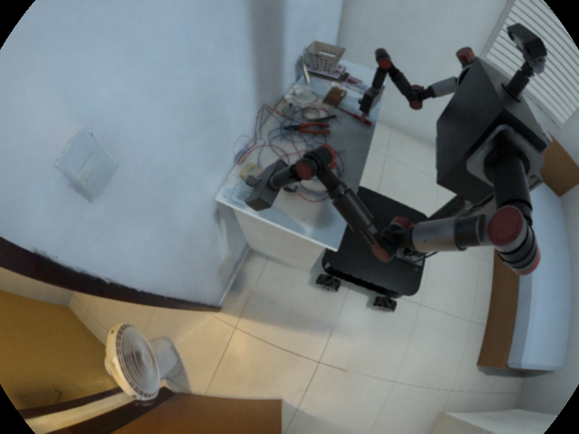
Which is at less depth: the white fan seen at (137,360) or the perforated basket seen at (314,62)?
white fan
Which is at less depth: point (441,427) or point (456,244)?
point (456,244)
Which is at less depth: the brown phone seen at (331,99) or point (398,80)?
point (398,80)
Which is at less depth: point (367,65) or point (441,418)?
point (441,418)
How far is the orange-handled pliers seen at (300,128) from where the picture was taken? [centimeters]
91.8
